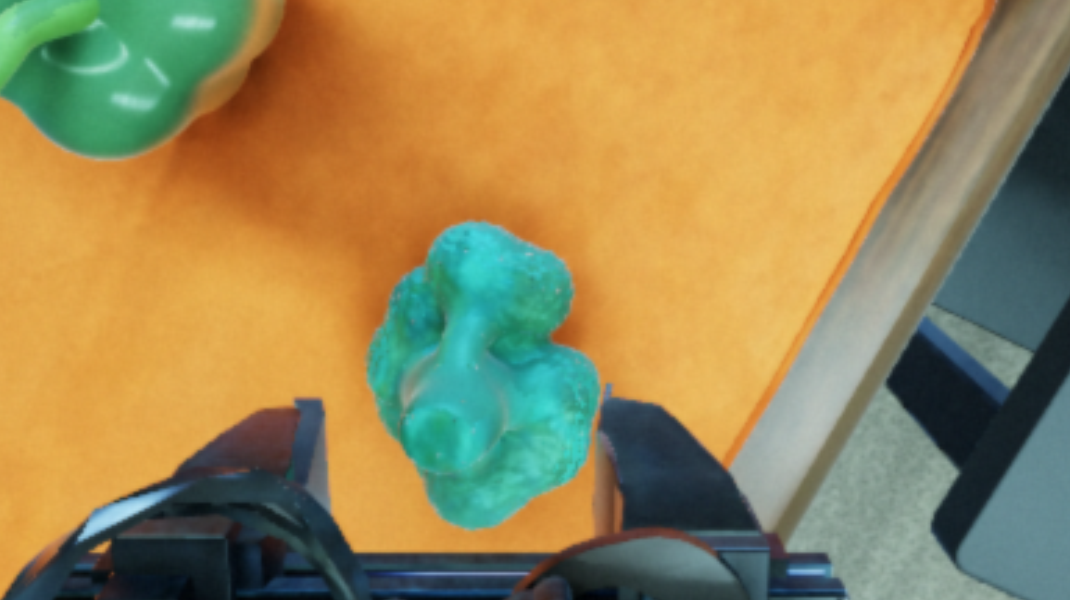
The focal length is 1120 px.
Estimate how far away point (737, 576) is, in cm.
12.4
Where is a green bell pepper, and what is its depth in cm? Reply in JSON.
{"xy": [134, 20], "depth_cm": 16.9}
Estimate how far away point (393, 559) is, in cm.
14.1
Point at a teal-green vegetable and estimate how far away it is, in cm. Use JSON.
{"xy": [451, 401], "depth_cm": 18.8}
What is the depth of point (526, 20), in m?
0.22
